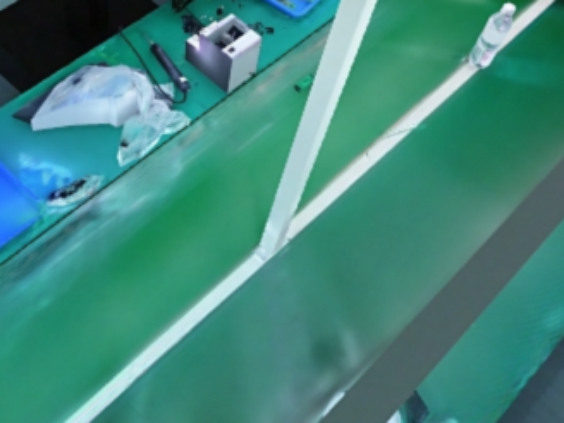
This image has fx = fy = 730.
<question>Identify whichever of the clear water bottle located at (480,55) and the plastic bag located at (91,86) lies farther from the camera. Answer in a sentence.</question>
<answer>The clear water bottle is the farther one.</answer>
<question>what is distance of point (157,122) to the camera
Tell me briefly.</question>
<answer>Depth: 1.99 meters.</answer>
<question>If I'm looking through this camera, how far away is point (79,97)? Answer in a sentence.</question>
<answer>Point (79,97) sits about 1.97 meters away.</answer>
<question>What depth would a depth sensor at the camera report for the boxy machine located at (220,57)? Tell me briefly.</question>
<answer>About 2.09 meters from the camera.</answer>
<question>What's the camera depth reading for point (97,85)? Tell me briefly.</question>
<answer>About 1.98 meters.</answer>
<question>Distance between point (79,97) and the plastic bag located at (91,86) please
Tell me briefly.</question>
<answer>~0.04 meters</answer>
